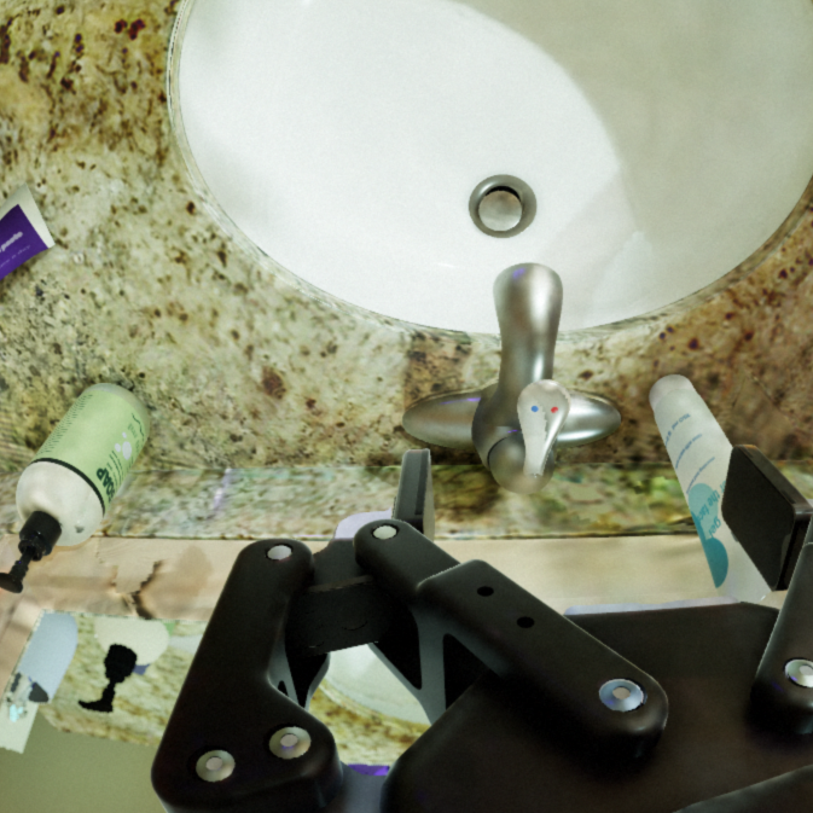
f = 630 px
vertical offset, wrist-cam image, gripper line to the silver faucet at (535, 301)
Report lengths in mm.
I'd say 10 millimetres up.
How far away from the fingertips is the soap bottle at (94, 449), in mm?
I estimate 356 millimetres.
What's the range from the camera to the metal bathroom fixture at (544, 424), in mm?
Looks like 321 millimetres.
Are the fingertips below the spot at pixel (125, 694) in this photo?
No.
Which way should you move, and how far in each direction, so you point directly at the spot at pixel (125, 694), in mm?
242 millimetres to the left and 208 millimetres down.
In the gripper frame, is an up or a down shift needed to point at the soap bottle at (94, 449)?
To aim directly at the soap bottle at (94, 449), the end effector must shift, in its own frame, down.
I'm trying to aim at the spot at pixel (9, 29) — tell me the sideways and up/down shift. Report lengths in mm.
Move 320 millimetres to the left and 210 millimetres up.
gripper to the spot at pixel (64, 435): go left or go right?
Left, I think.
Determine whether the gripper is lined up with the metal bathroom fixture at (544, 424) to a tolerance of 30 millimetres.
No.
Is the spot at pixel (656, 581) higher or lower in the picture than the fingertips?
The spot at pixel (656, 581) is lower in the picture.
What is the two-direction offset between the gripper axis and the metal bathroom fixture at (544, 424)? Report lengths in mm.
To line the gripper up with the metal bathroom fixture at (544, 424) in its own frame, it should move 12 millimetres to the right and 47 millimetres down.
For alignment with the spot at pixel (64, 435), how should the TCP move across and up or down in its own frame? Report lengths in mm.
In the tool frame, pointing the fingers straight at the spot at pixel (64, 435) calls for a shift of 304 millimetres to the left and 74 millimetres down.
